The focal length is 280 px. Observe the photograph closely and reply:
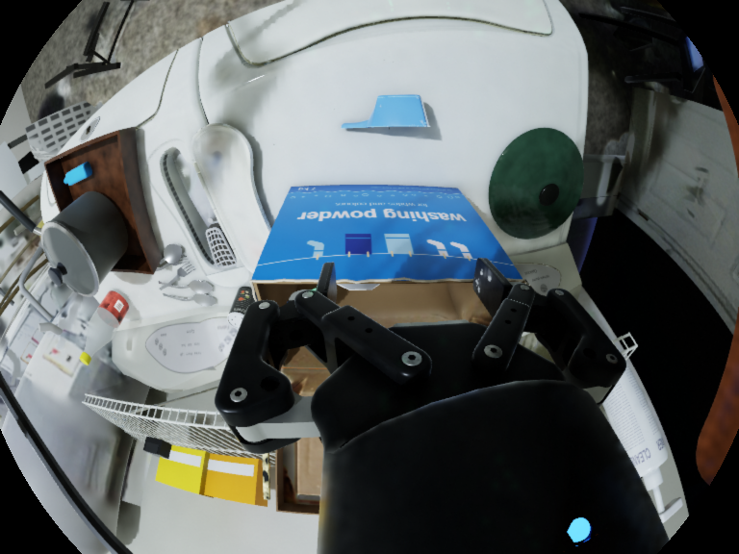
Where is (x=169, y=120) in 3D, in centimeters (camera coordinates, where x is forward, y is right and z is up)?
(32.3, -33.5, 26.2)

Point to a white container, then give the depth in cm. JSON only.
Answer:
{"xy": [218, 147], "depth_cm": 36.0}

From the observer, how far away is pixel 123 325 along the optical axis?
0.63 metres

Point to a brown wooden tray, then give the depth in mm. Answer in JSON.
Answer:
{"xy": [128, 195], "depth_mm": 345}

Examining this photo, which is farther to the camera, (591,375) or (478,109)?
(478,109)

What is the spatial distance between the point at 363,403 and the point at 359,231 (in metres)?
0.26

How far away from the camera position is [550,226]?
49.6 cm

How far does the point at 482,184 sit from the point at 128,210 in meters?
0.71

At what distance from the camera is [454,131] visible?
0.38 m

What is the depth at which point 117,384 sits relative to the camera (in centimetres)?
57.4

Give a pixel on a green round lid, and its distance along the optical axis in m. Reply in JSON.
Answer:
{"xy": [544, 176], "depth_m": 0.410}

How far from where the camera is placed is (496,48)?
0.941 ft

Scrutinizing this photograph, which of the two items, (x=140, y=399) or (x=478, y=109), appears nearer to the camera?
(x=478, y=109)

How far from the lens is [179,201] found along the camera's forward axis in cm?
44.1

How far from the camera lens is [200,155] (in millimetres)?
366

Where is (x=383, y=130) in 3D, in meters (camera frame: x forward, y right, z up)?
(0.381, 0.021, 0.225)

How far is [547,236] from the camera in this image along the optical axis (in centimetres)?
52.7

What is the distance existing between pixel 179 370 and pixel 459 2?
0.95 metres

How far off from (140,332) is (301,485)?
26.72 inches

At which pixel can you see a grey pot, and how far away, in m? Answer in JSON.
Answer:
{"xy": [109, 244], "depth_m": 0.371}

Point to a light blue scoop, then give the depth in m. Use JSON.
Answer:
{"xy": [391, 109], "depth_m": 0.313}

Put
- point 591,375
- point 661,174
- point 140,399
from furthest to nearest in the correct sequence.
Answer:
1. point 661,174
2. point 140,399
3. point 591,375
